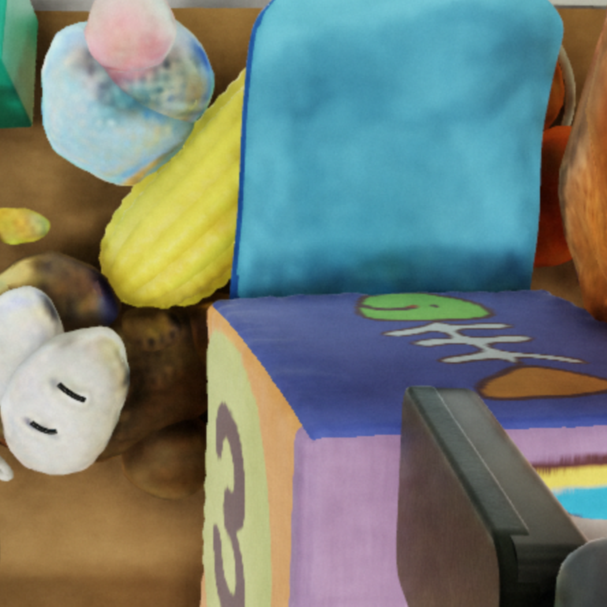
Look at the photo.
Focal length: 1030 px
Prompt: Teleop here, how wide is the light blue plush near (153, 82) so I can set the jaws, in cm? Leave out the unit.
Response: 3.8

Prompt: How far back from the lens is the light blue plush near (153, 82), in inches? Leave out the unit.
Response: 8.3

